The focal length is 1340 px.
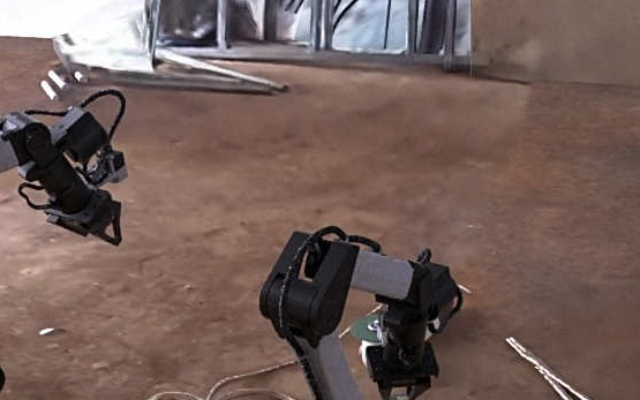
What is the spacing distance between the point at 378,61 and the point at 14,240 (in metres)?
1.258

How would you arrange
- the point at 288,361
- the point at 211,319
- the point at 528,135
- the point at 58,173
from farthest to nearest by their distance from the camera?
1. the point at 528,135
2. the point at 211,319
3. the point at 288,361
4. the point at 58,173

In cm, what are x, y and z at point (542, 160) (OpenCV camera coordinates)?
(49.7, -8.7, 303.0)

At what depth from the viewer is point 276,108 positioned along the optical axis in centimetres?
343.5

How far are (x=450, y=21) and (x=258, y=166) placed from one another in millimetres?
763

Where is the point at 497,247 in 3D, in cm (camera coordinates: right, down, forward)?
(35.0, 9.3, 266.1)

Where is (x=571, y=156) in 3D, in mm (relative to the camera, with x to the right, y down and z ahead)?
(564, -98, 3044)

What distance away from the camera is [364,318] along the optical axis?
2.257 meters

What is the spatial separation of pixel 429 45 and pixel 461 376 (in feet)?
5.274

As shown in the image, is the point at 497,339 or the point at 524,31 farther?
the point at 524,31

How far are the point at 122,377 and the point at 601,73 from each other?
1.686 metres

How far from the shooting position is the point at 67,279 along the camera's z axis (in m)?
2.645

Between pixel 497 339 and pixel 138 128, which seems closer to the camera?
pixel 497 339

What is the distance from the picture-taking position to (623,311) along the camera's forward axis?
2404mm

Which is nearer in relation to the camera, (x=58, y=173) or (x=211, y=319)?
(x=58, y=173)

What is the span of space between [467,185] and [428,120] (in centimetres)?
39.9

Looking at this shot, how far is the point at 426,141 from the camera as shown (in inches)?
125.07

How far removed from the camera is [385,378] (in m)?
2.000

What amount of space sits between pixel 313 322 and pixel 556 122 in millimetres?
1685

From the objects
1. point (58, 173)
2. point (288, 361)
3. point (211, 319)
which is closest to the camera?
point (58, 173)

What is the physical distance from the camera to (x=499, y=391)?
2190 mm

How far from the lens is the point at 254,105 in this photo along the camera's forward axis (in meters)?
3.469

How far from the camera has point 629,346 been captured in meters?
2.296
